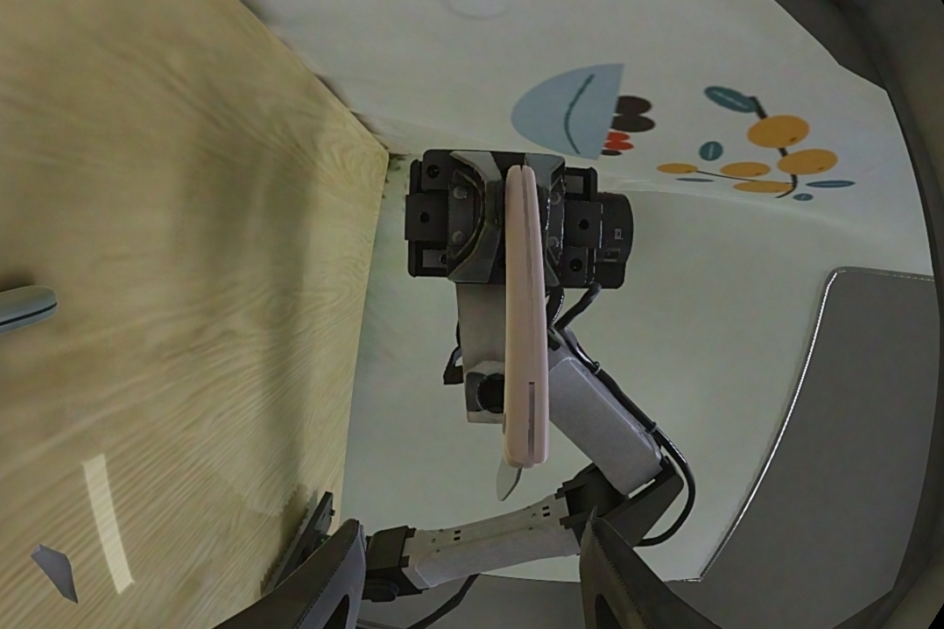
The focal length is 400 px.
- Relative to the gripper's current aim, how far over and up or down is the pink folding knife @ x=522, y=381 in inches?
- Right by 0.3 inches, then up by 1.7 inches.
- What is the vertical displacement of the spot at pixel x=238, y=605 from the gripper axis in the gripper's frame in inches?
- Down by 11.2 inches.
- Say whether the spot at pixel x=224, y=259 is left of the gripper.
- Yes.
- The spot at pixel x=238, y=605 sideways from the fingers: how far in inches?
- Left by 8.3 inches.
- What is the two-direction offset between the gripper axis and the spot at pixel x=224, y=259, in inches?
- Left by 6.2 inches, then up by 1.3 inches.
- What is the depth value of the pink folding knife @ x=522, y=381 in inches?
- About 3.2 inches.
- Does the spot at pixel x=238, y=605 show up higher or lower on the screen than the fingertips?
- Lower.
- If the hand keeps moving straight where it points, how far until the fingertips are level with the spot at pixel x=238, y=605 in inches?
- About 3.1 inches.
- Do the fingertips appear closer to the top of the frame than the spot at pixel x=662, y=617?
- Yes.
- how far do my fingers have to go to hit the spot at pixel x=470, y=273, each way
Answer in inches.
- Left by 0.2 inches, then up by 1.5 inches, then forward by 4.2 inches.
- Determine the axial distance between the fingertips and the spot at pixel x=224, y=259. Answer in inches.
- About 5.7 inches.
